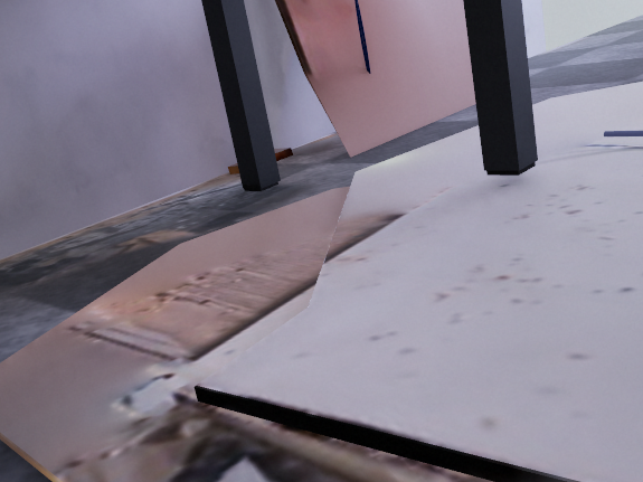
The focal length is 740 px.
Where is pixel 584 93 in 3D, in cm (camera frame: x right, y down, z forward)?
(43.7, -24.6, 126.9)

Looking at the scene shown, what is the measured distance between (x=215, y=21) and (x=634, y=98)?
2.080 ft

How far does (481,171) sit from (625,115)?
0.924 feet

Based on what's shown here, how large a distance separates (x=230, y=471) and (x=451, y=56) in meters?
1.226

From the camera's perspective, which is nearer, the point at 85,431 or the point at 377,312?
the point at 85,431

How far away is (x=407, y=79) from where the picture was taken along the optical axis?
1380 millimetres

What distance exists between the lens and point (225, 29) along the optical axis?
1037 millimetres

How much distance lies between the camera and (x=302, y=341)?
1.736ft

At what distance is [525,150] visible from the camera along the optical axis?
812mm

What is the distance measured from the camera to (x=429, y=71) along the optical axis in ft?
4.694

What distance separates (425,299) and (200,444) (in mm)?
209

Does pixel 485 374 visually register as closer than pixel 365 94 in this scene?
Yes

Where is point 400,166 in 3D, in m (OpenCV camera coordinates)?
(0.106, -0.101, 1.007)

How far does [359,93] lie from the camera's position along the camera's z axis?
1.286m

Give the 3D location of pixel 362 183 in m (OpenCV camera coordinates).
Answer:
(0.052, -0.073, 0.950)

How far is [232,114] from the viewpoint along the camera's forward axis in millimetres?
1090

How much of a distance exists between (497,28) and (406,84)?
2.004ft

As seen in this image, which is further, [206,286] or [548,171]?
[548,171]

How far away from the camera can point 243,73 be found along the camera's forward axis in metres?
1.061

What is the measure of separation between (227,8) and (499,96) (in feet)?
1.428

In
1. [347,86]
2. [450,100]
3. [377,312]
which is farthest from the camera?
[450,100]

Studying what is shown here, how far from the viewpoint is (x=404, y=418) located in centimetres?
41.1

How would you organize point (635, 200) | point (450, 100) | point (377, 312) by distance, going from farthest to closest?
point (450, 100) > point (635, 200) > point (377, 312)
